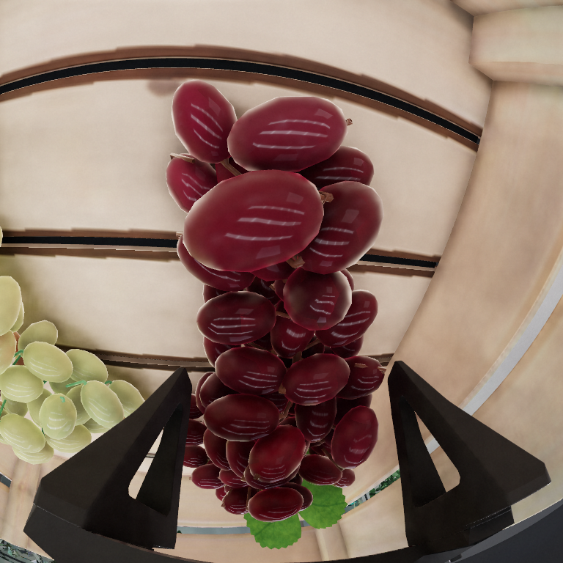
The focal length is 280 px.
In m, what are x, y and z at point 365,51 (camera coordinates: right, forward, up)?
(0.031, 0.077, 0.086)

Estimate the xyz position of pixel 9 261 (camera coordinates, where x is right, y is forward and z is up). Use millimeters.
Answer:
(-137, 94, 10)

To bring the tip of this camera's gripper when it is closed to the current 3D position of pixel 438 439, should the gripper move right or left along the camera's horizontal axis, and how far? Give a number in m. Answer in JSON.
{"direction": "right", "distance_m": 0.046}

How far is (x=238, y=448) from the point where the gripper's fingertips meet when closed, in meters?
0.047

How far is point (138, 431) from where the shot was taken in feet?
0.223

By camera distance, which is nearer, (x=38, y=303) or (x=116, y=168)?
(x=116, y=168)

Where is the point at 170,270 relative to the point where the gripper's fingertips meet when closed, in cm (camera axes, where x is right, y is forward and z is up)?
(-5.2, 0.2, 4.4)

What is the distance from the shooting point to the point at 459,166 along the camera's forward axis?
0.351 ft

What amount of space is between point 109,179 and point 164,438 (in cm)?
10.4

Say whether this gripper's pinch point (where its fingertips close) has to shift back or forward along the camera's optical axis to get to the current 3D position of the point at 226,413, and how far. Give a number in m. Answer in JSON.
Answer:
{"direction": "back", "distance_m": 0.030}

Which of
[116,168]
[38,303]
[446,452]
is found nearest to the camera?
[446,452]

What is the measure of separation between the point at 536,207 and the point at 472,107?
55mm

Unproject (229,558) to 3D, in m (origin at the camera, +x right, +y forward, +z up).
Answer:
(-0.051, 0.179, -0.275)

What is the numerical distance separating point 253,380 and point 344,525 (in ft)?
0.802

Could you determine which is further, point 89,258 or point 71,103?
point 89,258

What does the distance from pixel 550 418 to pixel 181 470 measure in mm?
149

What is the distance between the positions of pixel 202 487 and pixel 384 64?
234 mm

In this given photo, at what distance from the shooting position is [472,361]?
0.108 meters

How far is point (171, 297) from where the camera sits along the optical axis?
0.401 feet

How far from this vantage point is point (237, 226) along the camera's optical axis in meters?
0.042

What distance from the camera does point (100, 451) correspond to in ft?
0.184

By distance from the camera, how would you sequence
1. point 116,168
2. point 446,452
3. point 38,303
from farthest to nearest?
point 38,303 > point 116,168 > point 446,452

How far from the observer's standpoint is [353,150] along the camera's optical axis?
65mm

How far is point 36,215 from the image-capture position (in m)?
0.088

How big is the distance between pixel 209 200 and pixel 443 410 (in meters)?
0.088

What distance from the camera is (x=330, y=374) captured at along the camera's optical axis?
8.9 centimetres

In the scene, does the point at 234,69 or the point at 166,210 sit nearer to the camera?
the point at 234,69
